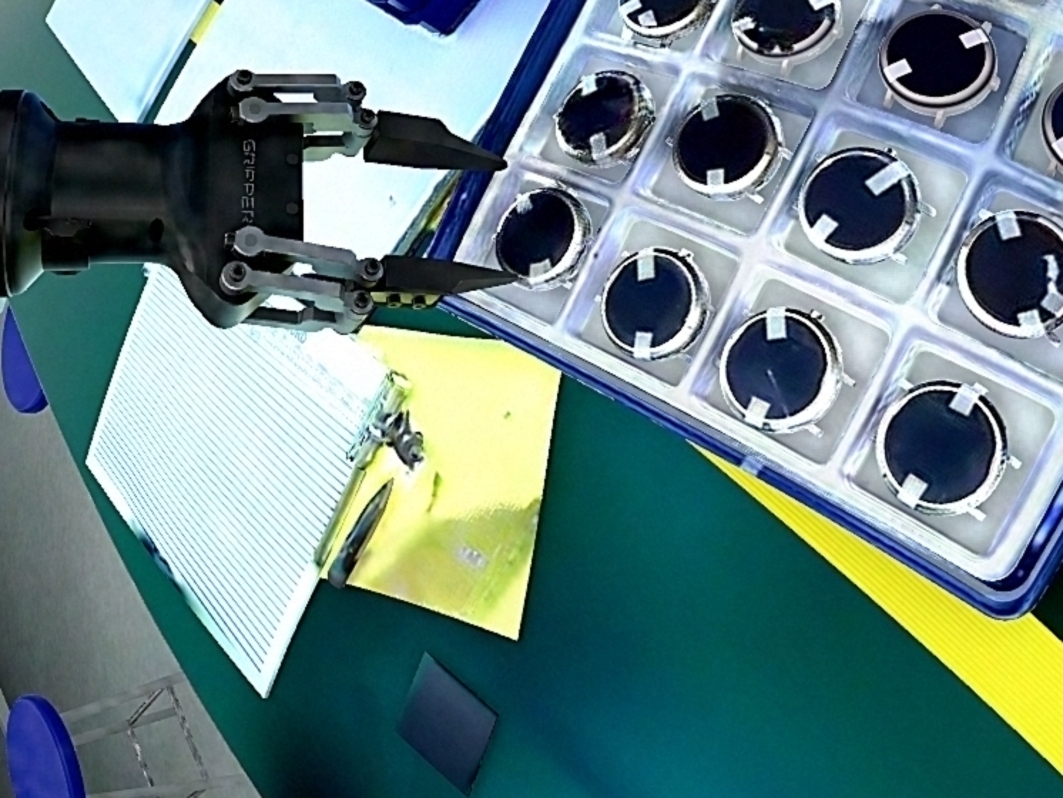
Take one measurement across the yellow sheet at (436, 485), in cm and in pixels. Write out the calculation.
Actual size ≈ 14.1 cm
Opposite edges: (418, 605), (459, 337)
Size in pixels = √((459 - 418)² + (605 - 337)²) = 271 px
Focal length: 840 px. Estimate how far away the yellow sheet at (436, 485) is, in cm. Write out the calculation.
Distance = focal length × actual size / size in pixels = 840 × 14.1 / 271 = 43.7 cm
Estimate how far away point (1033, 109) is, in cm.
25.3
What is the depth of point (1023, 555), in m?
0.27
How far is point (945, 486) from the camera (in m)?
0.26
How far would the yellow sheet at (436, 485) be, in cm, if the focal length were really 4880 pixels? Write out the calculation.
Distance = focal length × actual size / size in pixels = 4880 × 14.1 / 271 = 253.9 cm
